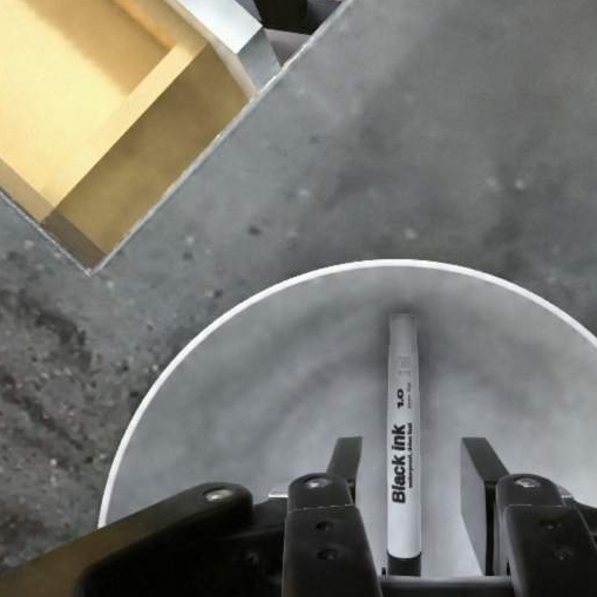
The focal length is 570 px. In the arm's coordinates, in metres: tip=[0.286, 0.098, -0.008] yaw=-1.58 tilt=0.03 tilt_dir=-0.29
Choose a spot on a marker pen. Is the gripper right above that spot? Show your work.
Marker pen: pixel (408, 526)
Where the gripper would land: (404, 434)
Gap right in the picture: about 0.001 m
Gap up in the picture: about -0.032 m
Picture right, in the arm's axes = (cos(yaw), sin(yaw)) = (cos(-1.58), sin(-1.58)) = (-0.009, -1.000)
Picture up, in the arm's axes = (-sin(yaw), cos(yaw)) = (1.000, -0.009)
Move = gap right * picture right + gap up * picture up = 0.001 * (-0.009, -1.000) + (-0.032) * (1.000, -0.009) = (-0.032, -0.001) m
Target = tip + move = (0.286, 0.098) + (-0.032, -0.001) = (0.254, 0.097) m
Distance to move = sqrt((-0.032)^2 + (-0.001)^2) = 0.032 m
Lined up (within 0.02 m)? 0.032 >= 0.02, so no
